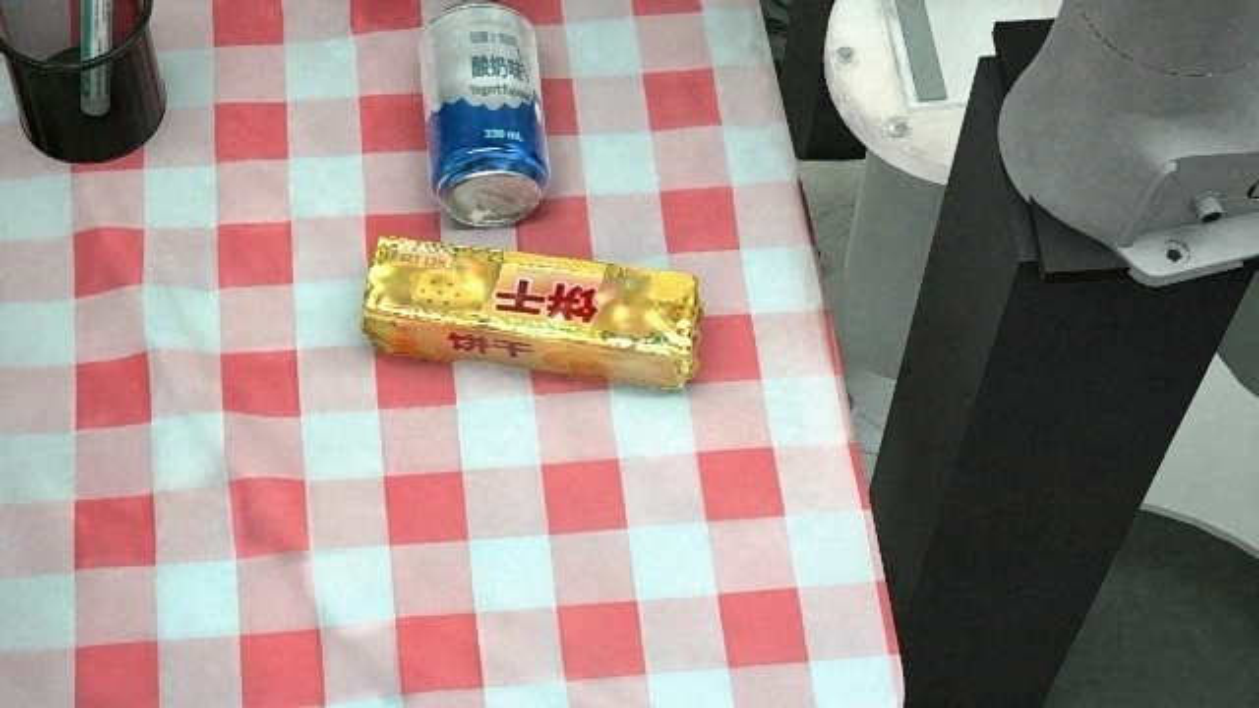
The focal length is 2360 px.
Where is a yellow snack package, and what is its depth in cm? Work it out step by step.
Position in the image: (455, 313)
Endpoints: (363, 291), (700, 333)
Span in the image = sqrt((700 - 363)^2 + (333 - 291)^2) = 340 px
True span: about 17.6 cm
Distance = focal length * true span / span in the image = 2360 * 17.6 / 340 = 122.2 cm
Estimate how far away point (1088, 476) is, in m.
1.552
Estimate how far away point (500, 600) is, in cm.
118.4
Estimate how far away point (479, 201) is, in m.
1.284
